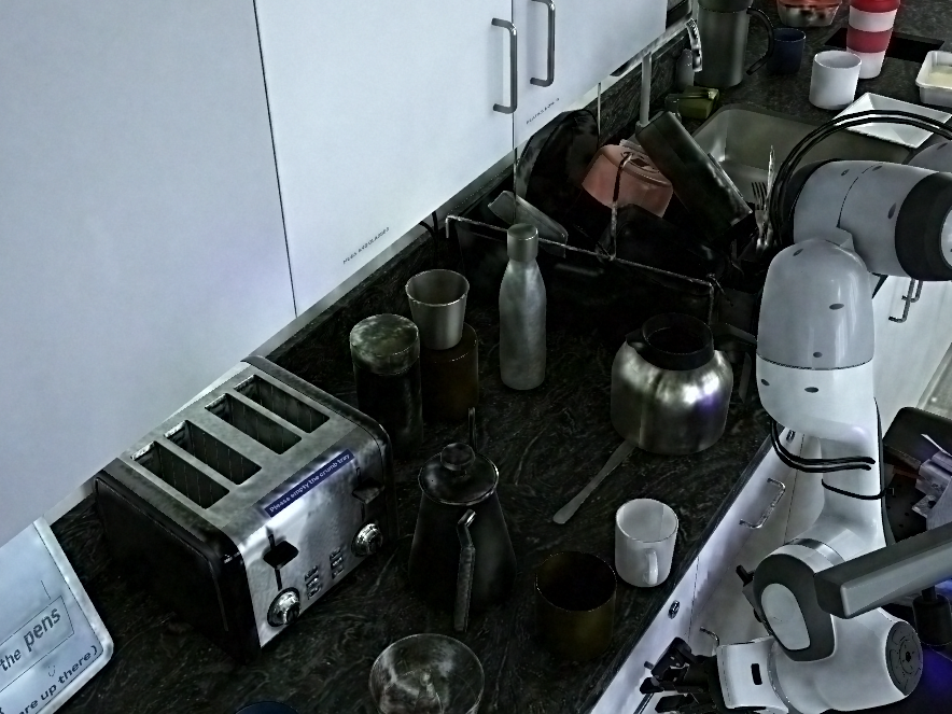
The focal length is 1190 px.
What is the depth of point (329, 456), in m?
1.385
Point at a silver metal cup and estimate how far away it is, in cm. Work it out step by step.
Position in the image: (443, 316)
Edge pixels: (437, 269), (437, 349)
Apparent size = 349 − 269 = 80 px
True size ≈ 11.3 cm
Depth = focal length × true size ÷ apparent size = 1190 × 11.3 ÷ 80 = 168.1 cm
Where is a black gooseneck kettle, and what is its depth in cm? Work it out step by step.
Position in the image: (446, 572)
Edge pixels: (414, 531), (502, 513)
Apparent size = √((502 − 414)² + (531 − 513)²) = 90 px
True size ≈ 10.8 cm
Depth = focal length × true size ÷ apparent size = 1190 × 10.8 ÷ 90 = 142.8 cm
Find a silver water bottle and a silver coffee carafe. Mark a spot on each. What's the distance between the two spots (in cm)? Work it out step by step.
Silver water bottle: pixel (527, 367), depth ≈ 172.4 cm
Silver coffee carafe: pixel (654, 375), depth ≈ 157.8 cm
Offset in the image plane ≈ 15.3 cm
Depth offset = 172.4 − 157.8 = 14.6 cm
Straight-line distance = √(offset in the image plane² + depth offset²) = √(15.3² + 14.6²) = 21.1 cm
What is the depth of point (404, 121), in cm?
120.0
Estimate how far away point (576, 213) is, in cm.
201.6
